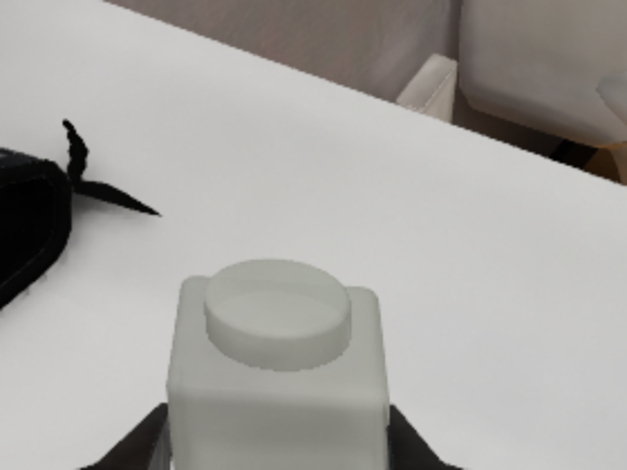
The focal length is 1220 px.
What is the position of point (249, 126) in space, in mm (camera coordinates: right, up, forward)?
(-15, 26, 298)

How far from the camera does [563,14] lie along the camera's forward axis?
1.03 metres

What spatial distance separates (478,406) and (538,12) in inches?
32.51

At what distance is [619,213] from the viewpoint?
26.3 cm

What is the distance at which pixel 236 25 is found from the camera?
817mm

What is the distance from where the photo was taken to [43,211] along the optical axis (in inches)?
12.03

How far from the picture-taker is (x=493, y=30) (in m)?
1.08

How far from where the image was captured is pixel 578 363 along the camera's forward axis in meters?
0.26

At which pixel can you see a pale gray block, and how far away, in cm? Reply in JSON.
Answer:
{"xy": [240, 381], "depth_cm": 17.3}

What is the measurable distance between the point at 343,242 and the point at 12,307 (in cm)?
8.2

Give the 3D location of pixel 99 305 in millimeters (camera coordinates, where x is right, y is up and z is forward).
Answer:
(-52, -17, 296)

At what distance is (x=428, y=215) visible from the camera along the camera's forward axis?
27.6 cm

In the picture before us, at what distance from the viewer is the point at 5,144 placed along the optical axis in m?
0.33

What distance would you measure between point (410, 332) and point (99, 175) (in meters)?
0.09

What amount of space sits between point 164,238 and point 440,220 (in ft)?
0.23
